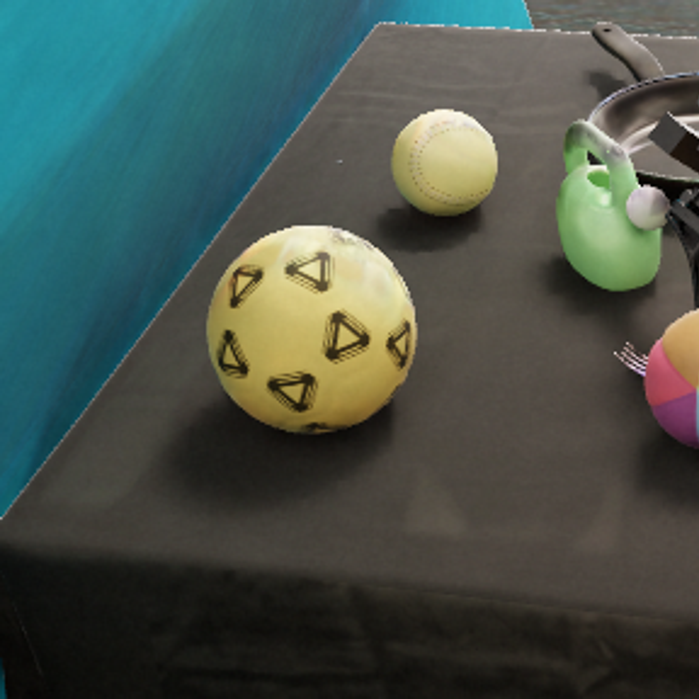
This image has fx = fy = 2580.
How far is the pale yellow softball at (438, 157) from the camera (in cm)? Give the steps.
True size ≈ 9.4 cm
Edge pixels: (407, 126), (482, 201)
Size in the image = √((482 − 407)² + (201 − 126)²) = 106 px
Distance from the camera = focal length × true size ÷ size in the image = 2580 × 9.4 ÷ 106 = 228.8 cm
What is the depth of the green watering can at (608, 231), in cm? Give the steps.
True size ≈ 12.5 cm
Edge pixels: (602, 288), (619, 145)
Size in the image = √((619 − 602)² + (288 − 145)²) = 144 px
Distance from the camera = focal length × true size ÷ size in the image = 2580 × 12.5 ÷ 144 = 224.0 cm
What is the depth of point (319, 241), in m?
1.974
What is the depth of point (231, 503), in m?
1.937
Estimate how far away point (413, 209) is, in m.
2.342
